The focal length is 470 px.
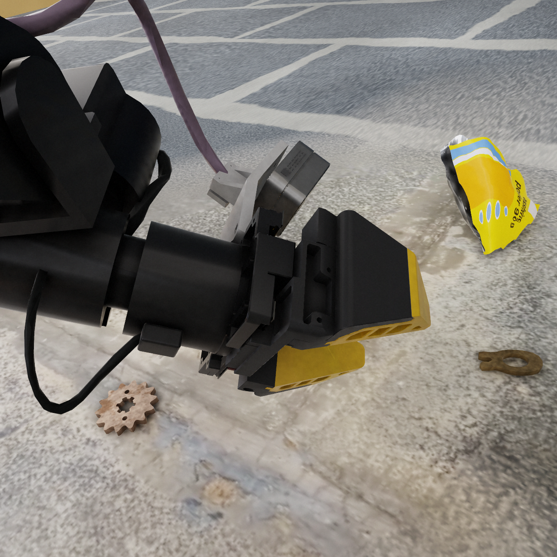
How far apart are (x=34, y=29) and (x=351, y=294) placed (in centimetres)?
15.3

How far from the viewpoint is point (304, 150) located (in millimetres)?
270

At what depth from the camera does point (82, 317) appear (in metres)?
0.211

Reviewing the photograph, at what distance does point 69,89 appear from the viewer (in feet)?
0.558

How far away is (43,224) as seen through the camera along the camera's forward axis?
17.8 centimetres

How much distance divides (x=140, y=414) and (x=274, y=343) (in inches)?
11.22

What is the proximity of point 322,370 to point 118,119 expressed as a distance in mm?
181

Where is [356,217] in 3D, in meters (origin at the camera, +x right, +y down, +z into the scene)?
(0.036, -0.028, 0.218)

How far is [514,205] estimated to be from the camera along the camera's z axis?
21.29 inches

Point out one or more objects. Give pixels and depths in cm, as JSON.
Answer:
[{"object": "rusty brown sprocket", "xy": [121, 420], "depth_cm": 43.6}, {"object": "torn yellow packet", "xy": [489, 206], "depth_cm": 53.4}]

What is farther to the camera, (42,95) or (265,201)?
(265,201)

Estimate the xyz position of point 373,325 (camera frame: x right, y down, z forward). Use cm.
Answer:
(4.0, 2.0, 19.9)

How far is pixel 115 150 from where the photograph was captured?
237 mm

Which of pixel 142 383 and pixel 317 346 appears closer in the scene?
pixel 317 346

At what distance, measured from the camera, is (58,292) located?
200mm

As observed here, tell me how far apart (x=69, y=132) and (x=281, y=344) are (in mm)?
116

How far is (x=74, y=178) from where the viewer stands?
0.553 feet

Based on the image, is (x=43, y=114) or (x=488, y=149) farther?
(x=488, y=149)
